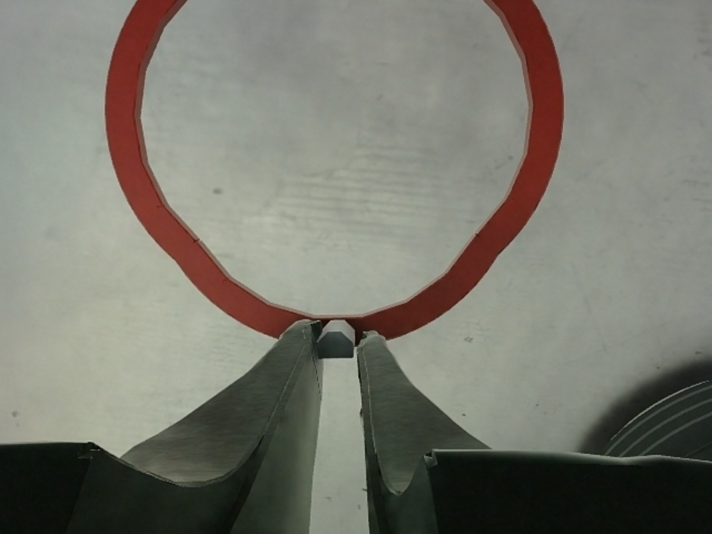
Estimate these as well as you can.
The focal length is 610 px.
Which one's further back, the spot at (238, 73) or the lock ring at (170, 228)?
spot at (238, 73)

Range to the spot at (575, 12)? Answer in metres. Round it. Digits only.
0.22

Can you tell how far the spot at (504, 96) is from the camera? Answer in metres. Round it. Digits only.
0.23

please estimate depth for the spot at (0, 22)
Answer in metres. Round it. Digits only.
0.22

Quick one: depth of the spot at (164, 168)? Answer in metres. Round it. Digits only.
0.24

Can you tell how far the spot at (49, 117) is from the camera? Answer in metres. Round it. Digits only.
0.24

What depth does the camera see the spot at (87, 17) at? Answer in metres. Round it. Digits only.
0.22

